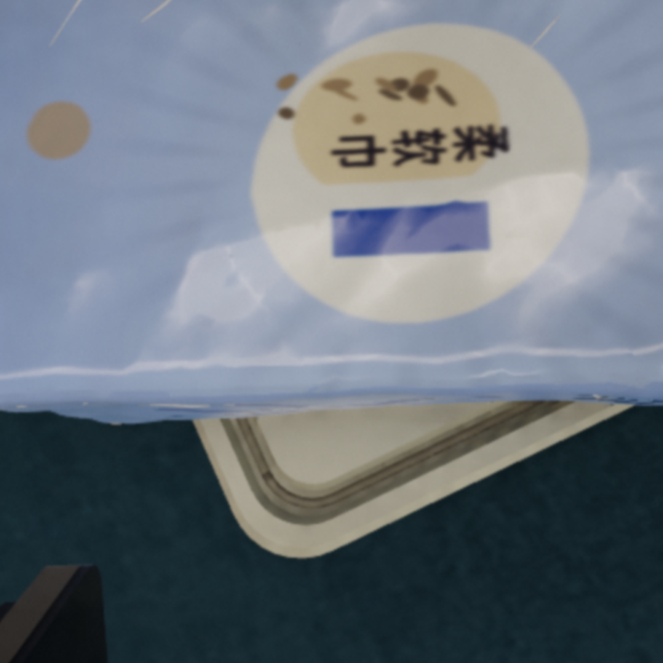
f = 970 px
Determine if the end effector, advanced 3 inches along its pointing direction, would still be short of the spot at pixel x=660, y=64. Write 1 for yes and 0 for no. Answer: 0
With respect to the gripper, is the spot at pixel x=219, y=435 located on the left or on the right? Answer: left
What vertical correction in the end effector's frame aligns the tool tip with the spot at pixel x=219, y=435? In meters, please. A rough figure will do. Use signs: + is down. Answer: 0.02
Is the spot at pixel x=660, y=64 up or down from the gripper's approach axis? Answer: up
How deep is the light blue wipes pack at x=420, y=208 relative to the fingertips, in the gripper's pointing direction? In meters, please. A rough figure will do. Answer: 0.05
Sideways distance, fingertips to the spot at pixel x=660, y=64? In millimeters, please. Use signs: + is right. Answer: 54
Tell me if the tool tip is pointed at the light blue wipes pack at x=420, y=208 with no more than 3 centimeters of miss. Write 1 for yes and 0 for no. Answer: 0
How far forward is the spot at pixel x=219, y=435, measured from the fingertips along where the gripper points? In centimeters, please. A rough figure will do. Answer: 16
